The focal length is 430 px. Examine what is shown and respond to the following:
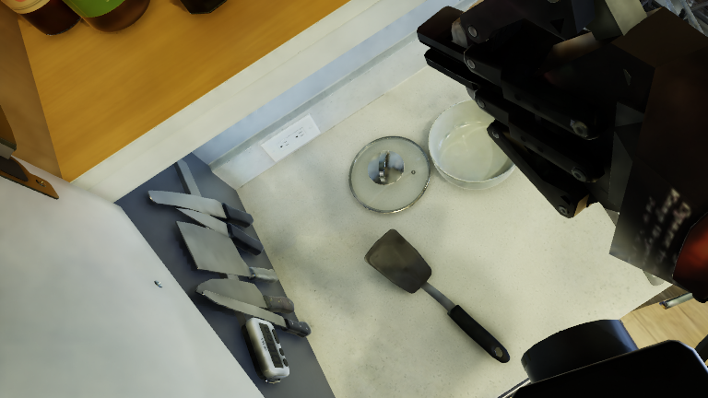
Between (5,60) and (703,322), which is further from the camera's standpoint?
(703,322)

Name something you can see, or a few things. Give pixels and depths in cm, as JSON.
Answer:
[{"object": "glass pot lid", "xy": [398, 171], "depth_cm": 87.5}, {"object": "carving knife", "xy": [221, 228], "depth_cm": 70.6}, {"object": "cleaver", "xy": [216, 257], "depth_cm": 60.7}, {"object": "black spatula", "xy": [408, 262], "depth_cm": 80.6}, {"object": "kitchen timer", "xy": [263, 333], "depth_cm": 57.4}]

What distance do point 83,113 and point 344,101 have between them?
59.8 cm

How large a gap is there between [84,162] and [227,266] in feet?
0.94

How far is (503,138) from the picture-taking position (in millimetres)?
207

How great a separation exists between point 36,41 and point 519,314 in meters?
0.78

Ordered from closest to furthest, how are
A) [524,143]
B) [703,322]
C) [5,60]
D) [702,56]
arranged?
[702,56]
[524,143]
[5,60]
[703,322]

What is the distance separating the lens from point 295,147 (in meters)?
0.97

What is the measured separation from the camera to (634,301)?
2.369 ft

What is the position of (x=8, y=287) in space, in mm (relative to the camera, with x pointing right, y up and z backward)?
(-156, -40, -196)

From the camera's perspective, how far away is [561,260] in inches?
30.38

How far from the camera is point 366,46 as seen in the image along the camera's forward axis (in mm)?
866

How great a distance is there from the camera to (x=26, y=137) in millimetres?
360

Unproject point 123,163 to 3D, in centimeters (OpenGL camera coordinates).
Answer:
(-20.2, 3.1, -38.1)

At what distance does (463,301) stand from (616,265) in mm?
267

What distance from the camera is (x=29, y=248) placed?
23.5 cm

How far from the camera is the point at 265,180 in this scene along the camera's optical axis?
0.98m

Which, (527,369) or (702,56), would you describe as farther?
(702,56)
